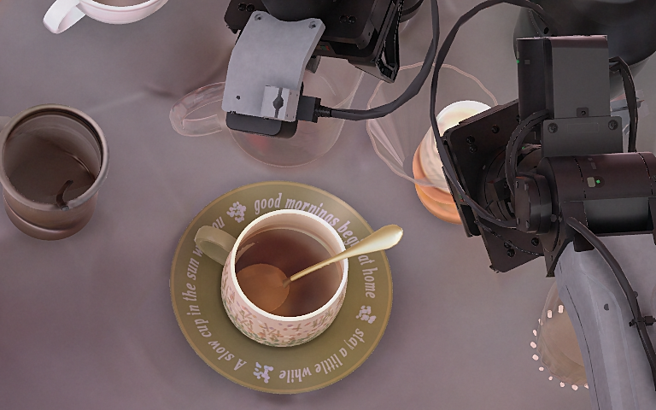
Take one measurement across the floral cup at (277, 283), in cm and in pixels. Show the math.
Actual span: about 10.0 cm
Edge pixels: (263, 215), (291, 345)
Span in the image = sqrt((291 - 263)^2 + (345 - 215)^2) = 133 px
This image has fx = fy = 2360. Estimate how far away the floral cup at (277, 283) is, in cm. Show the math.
Distance from the camera = focal length * actual span / span in the image = 2360 * 10.0 / 133 = 177.4 cm
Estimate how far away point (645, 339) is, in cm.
134.4
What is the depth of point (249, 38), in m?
1.529
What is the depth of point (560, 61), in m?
1.439
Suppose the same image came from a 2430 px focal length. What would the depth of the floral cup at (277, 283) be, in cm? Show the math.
Distance from the camera = focal length * actual span / span in the image = 2430 * 10.0 / 133 = 182.7 cm
